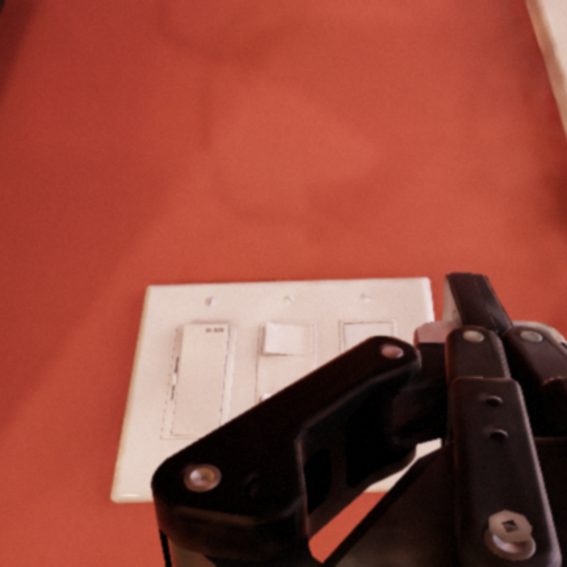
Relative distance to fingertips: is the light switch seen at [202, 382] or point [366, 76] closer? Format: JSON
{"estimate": "light switch seen at [202, 382]"}
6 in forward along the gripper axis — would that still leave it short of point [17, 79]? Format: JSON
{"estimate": true}
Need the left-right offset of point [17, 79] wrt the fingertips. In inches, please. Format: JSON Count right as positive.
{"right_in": -11.3}
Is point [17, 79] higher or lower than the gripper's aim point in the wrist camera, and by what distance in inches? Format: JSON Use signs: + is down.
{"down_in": -1.6}
